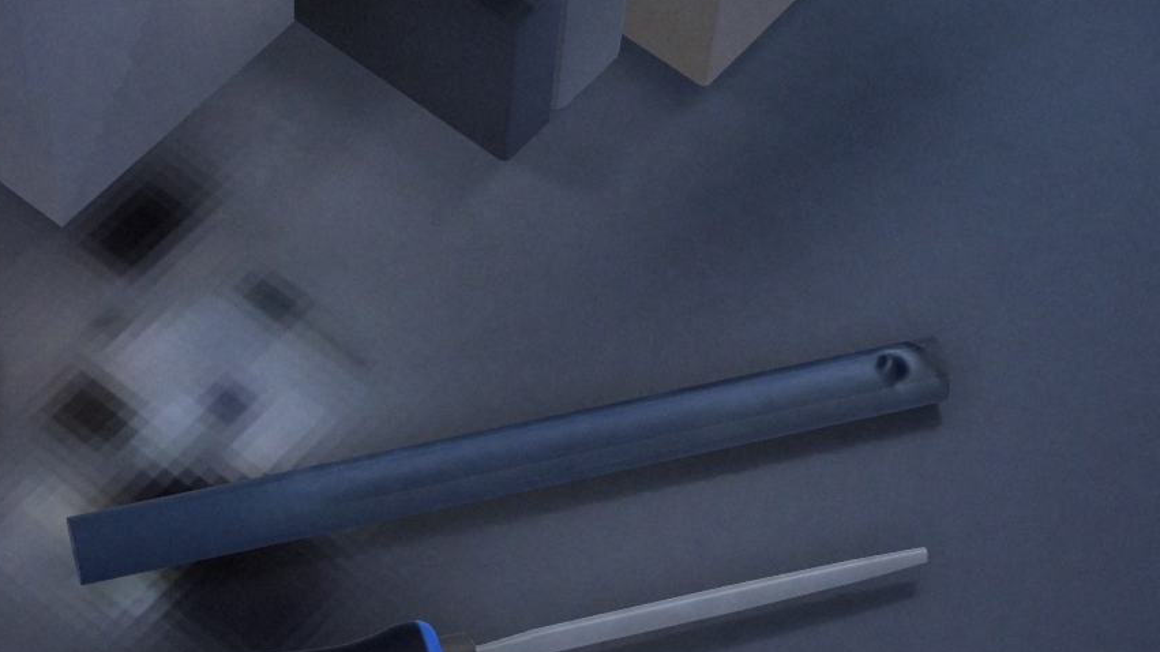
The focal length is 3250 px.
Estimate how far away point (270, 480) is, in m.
0.642
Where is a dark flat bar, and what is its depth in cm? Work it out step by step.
Position in the image: (633, 437)
Endpoints: (72, 551), (947, 367)
Apparent span = √((947 − 72)² + (551 − 367)²) = 894 px
Physical span ≈ 18.1 cm
Distance from the camera = focal length × physical span ÷ apparent span = 3250 × 18.1 ÷ 894 = 65.8 cm
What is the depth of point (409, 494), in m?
0.644
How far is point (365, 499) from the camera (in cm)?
64.2
